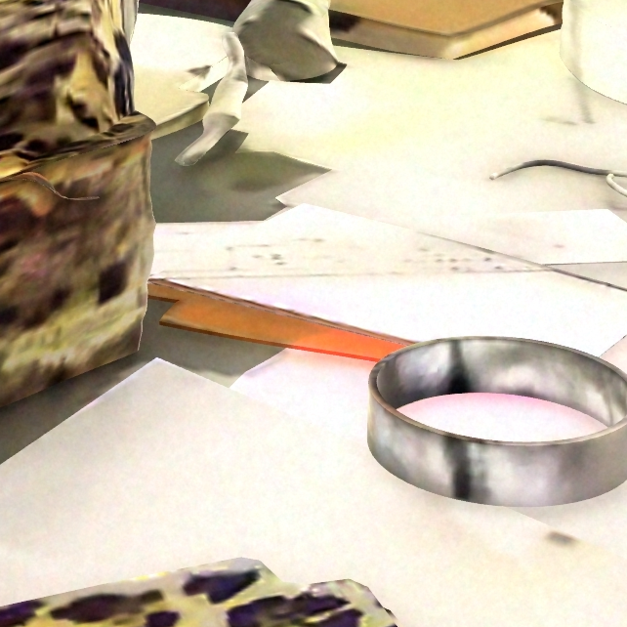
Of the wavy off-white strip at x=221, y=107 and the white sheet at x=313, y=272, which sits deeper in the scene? The wavy off-white strip.
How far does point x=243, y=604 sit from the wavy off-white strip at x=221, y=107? 44.3 centimetres.
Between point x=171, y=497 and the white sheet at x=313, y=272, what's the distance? 17.1 centimetres.
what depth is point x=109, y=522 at 47.4 centimetres.
